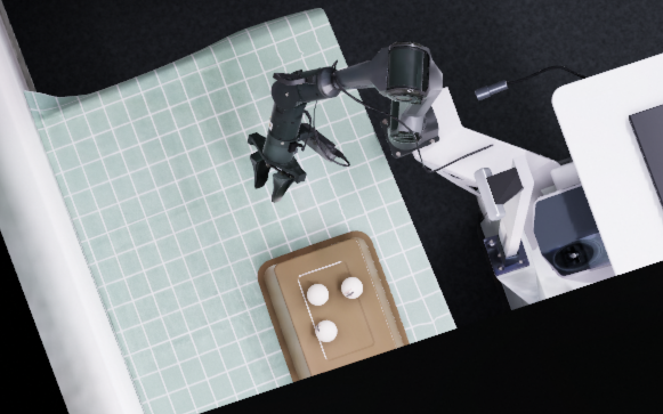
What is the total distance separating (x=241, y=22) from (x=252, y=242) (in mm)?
1001

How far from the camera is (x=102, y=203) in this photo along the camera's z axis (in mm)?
4647

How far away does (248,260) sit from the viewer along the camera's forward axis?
15.142ft

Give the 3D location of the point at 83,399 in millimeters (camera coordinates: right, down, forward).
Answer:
(-265, 206, 2581)

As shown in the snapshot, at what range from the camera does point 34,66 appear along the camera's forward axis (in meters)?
5.48

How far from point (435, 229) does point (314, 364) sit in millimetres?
968

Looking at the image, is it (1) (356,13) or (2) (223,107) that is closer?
(2) (223,107)

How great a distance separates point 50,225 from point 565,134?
4.419ft

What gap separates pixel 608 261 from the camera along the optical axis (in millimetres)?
4584

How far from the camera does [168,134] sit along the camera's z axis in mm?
4678

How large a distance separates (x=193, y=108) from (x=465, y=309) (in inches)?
37.36

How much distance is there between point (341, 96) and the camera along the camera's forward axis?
4.69 meters

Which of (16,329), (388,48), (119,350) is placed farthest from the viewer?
(16,329)

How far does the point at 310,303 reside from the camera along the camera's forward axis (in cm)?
450.2

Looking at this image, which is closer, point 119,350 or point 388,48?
point 388,48

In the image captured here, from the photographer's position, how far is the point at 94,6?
18.079 feet

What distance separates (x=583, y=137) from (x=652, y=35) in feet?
3.16

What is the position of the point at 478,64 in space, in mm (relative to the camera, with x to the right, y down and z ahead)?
(333, -323, 5464)

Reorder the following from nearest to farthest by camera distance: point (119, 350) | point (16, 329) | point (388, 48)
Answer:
1. point (388, 48)
2. point (119, 350)
3. point (16, 329)

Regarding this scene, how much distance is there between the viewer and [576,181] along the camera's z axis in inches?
184.90

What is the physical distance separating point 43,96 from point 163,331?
53.8 centimetres

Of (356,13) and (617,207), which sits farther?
(356,13)

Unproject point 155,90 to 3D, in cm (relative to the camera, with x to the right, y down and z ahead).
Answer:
(-34.2, -22.7, 469.9)
